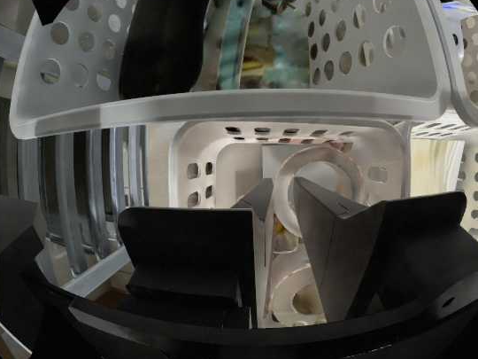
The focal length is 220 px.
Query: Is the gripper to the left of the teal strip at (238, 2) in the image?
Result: No.
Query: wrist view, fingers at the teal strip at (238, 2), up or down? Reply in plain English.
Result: The gripper should go up.
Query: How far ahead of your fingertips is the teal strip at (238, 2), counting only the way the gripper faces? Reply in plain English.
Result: Approx. 6.0 cm.
